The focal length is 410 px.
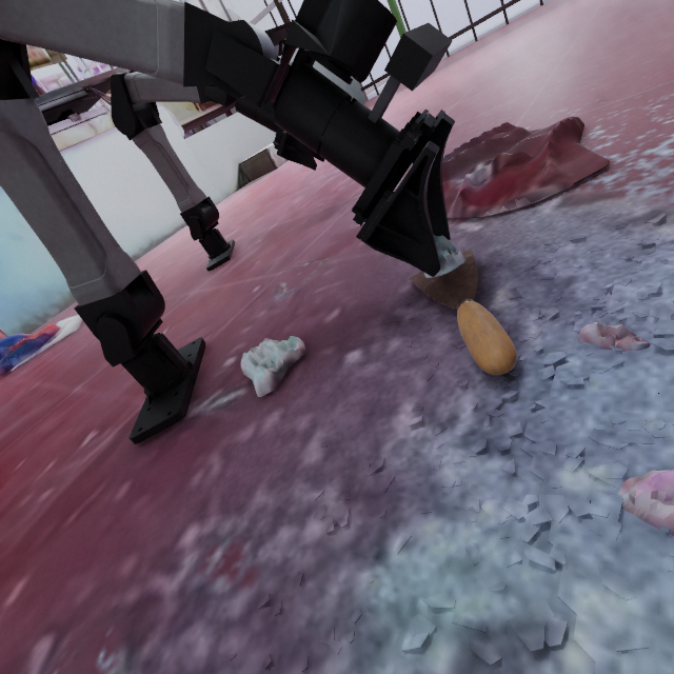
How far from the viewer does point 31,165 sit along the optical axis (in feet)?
1.283

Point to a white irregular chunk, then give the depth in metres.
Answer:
(280, 356), 0.444 metres

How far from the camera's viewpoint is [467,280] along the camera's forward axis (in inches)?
15.74

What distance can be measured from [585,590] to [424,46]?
330 millimetres

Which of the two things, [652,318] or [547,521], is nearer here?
[547,521]

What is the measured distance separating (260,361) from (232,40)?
0.964 ft

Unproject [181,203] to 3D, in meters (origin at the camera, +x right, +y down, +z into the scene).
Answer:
(-0.398, -0.341, 1.055)

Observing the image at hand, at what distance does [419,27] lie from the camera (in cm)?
31.5

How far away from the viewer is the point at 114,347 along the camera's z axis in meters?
0.478

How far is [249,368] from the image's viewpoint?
0.462 m

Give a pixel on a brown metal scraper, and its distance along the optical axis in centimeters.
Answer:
(453, 286), 40.3 centimeters

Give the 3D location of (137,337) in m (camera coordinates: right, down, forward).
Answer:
(-0.232, 0.001, 0.479)

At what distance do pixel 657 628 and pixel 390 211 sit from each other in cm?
31.9

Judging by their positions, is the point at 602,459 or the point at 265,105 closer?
the point at 602,459

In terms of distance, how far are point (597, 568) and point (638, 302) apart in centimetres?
18.6

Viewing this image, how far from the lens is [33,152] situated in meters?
0.391

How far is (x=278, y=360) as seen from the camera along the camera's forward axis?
443 mm

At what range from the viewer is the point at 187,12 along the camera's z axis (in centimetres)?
31.7

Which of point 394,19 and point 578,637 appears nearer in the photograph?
point 578,637
